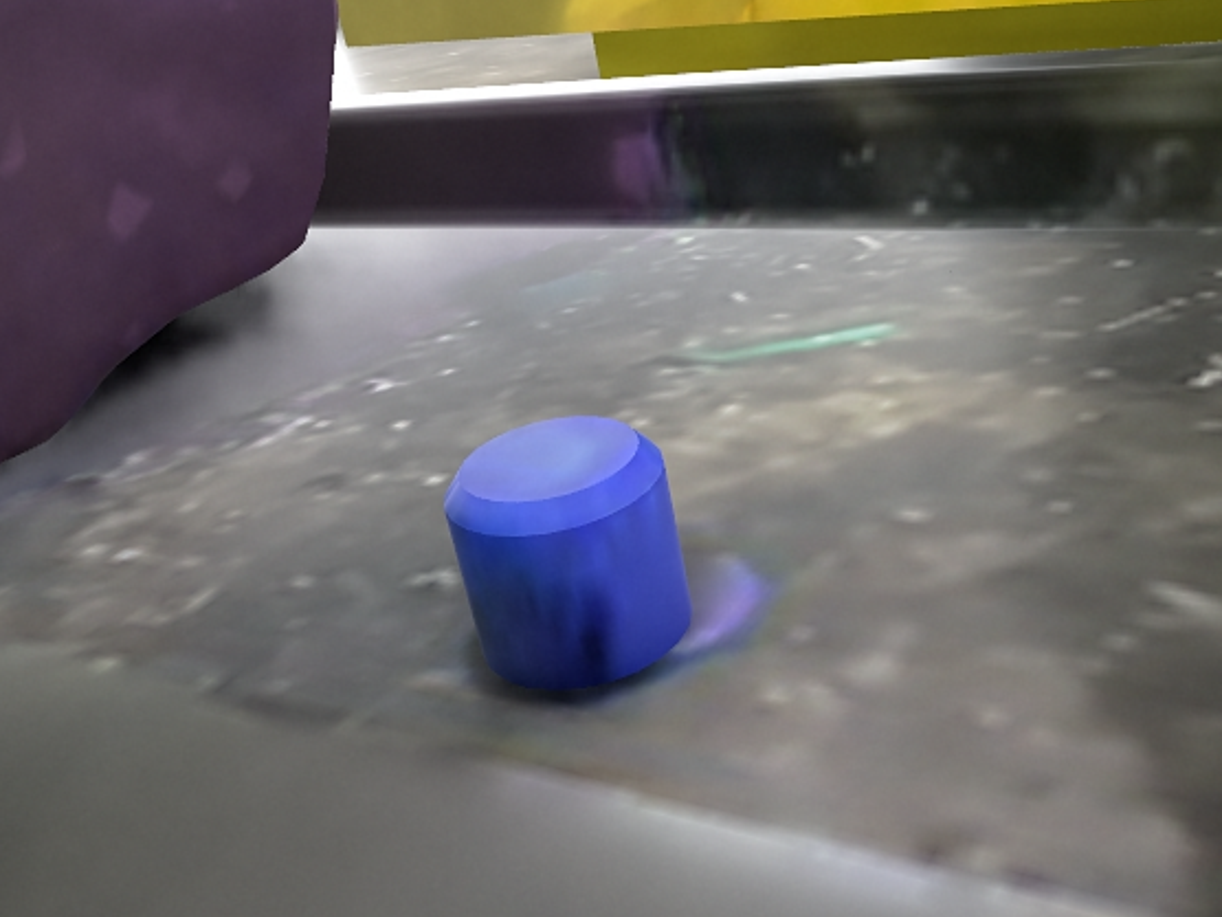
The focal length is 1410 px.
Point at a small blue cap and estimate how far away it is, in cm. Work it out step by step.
Pixel: (587, 515)
Opposite edges: (538, 422), (603, 683)
Apparent size = √((603 - 538)² + (683 - 422)²) = 269 px
Real size ≈ 3.3 cm
Depth = focal length × real size / apparent size = 1410 × 3.3 / 269 = 17.3 cm
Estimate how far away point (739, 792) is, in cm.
14.5
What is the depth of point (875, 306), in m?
0.262
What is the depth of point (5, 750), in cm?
17.7
